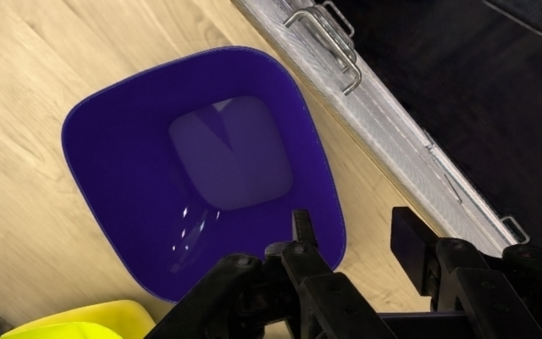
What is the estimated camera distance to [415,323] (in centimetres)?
9.0

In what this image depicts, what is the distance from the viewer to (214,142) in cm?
35.4

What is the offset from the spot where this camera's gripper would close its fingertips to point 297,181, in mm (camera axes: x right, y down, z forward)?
(-10, -15, 178)

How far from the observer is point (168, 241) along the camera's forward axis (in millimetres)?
360

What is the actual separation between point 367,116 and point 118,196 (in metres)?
0.301

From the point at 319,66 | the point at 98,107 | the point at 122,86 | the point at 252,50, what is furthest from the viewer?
the point at 319,66

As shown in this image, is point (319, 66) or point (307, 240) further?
point (319, 66)

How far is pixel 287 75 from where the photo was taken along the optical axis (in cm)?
23.7

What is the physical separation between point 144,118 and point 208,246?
13.5 centimetres

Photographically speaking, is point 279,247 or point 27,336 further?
point 27,336

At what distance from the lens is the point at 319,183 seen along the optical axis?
303mm

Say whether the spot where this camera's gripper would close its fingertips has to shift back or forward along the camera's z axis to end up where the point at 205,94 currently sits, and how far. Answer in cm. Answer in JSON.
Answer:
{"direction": "forward", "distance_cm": 14.9}

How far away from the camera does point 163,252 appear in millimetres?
354

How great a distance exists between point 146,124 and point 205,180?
7.8 cm

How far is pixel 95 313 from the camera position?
37.7 centimetres

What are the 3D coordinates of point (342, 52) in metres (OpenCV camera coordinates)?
(0.080, -0.130, 0.417)

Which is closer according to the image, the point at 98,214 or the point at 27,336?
the point at 98,214

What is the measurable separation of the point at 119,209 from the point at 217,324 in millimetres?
262

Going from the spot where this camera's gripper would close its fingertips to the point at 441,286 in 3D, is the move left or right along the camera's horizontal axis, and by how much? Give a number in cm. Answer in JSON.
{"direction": "right", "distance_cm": 1.8}

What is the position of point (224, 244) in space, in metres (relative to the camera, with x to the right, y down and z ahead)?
(-0.045, 0.072, 0.362)

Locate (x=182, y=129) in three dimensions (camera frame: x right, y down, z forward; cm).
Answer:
(-8.3, -3.8, 35.4)

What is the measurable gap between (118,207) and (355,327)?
28.9cm

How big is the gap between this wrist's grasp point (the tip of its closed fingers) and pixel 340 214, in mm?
102

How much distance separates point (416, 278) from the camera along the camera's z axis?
0.140m

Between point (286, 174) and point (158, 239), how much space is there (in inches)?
5.33

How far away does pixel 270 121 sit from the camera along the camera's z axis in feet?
1.103

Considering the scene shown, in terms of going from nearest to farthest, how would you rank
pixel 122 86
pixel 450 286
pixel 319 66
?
pixel 450 286
pixel 122 86
pixel 319 66
